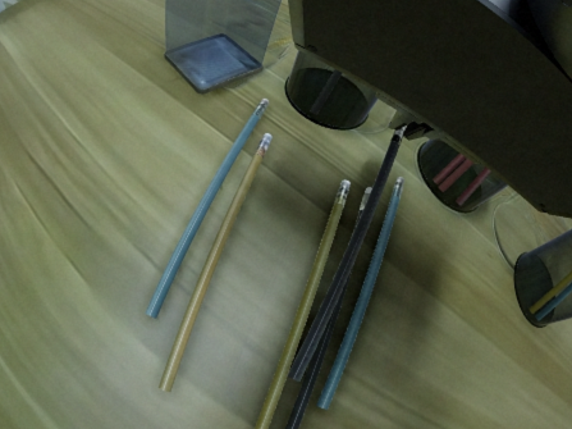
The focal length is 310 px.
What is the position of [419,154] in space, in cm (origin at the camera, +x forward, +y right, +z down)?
(26.5, 12.5, -5.7)

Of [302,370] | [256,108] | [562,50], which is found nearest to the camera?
[562,50]

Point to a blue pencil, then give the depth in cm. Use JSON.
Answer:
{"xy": [390, 217], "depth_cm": 21.8}

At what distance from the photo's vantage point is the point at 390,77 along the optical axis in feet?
0.33

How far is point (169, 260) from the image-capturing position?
169 mm

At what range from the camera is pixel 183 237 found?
0.17 metres

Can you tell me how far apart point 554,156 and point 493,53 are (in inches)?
1.85

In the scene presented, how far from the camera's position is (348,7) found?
0.07 meters

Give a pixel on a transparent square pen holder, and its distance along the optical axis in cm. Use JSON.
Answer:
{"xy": [227, 12], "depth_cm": 17.7}

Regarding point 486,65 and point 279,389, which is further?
point 279,389

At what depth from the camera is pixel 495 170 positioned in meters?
0.12

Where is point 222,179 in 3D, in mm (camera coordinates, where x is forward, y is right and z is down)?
(199, -43, -23)

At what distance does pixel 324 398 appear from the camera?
0.15 metres

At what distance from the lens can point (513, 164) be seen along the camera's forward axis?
0.323 feet

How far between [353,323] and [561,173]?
0.462 feet

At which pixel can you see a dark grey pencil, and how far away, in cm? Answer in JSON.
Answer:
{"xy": [325, 310], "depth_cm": 15.2}

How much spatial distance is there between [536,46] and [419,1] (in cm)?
2.8

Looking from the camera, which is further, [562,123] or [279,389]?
[279,389]

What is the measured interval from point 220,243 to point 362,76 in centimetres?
12.1

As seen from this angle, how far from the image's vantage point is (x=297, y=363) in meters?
0.14
